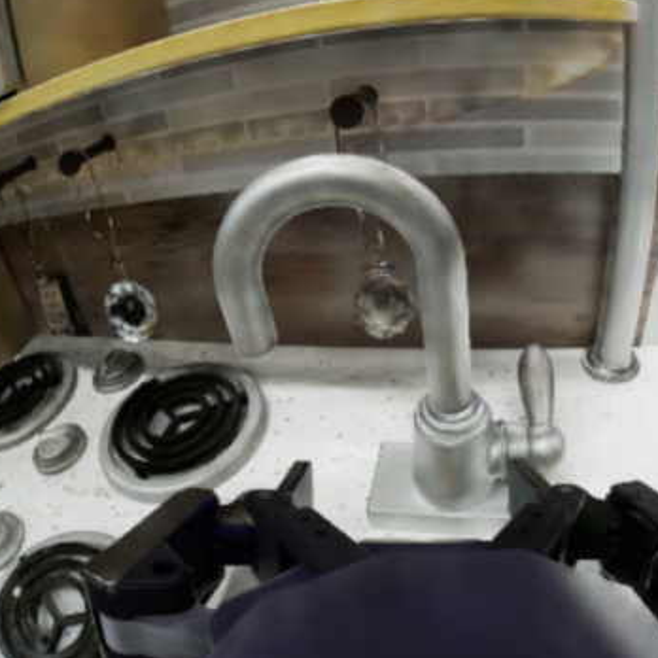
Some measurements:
Measured from the camera, point (579,346) is 33.1cm away.
Measured from the camera, point (634,195) is 22.7cm away.
Measured from the camera, the tap lever at (536,394) is 23.5cm away.
Measured from the camera, the tap spout at (244,259) is 17.6cm away.
Measured from the camera, point (657,133) is 20.3cm away.
Measured from the camera, point (70,311) is 46.7cm away.
Between point (309,61) and point (392,197), the lens is nearest to point (392,197).
Point (657,133) and the tap lever at (536,394) sit about 16.0cm from each other.
